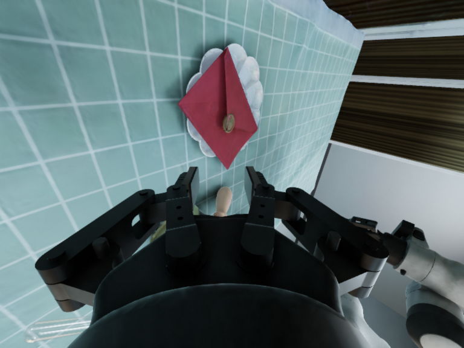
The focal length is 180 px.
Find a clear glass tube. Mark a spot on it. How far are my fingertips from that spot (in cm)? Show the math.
Where the fingertips would meet: at (221, 178), depth ~ 15.8 cm
Clear glass tube: at (74, 325), depth ~ 23.6 cm
Forward = object depth - fingertip depth = 23.6 - 15.8 = 7.8 cm
Right of the fingertips ~ -20.1 cm
Down from the fingertips ~ 19.7 cm
Distance = sqrt(forward**2 + right**2 + down**2) = sqrt(7.8**2 + (-20.1)**2 + 19.7**2) = 29.2 cm
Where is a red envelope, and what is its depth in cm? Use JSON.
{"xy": [214, 95], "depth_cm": 26.1}
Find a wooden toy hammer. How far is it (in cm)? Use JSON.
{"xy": [224, 206], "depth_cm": 34.4}
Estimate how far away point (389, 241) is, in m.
0.465
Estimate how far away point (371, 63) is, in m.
0.998
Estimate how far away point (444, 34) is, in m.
0.664
